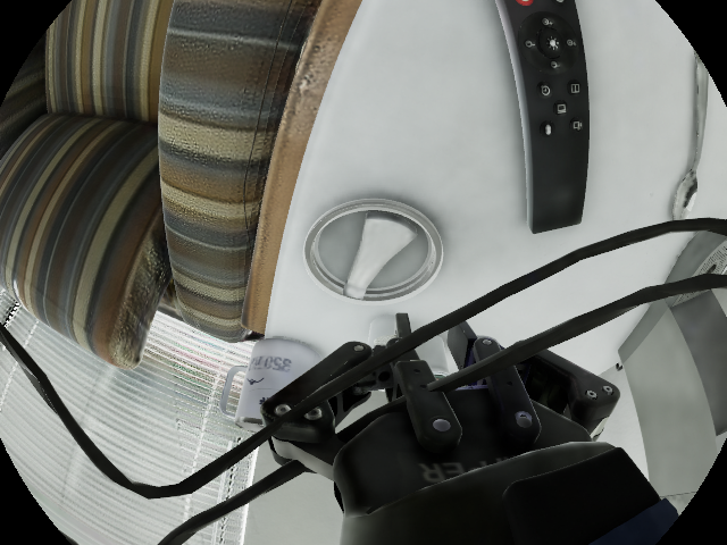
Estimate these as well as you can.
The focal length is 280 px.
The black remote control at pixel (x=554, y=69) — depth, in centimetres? Roughly 7.8 cm from the viewpoint.
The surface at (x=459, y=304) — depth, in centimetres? Roughly 22.8 cm from the viewpoint.
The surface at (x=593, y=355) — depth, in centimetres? Roughly 31.2 cm from the viewpoint.
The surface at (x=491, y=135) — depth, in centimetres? Roughly 12.3 cm from the viewpoint.
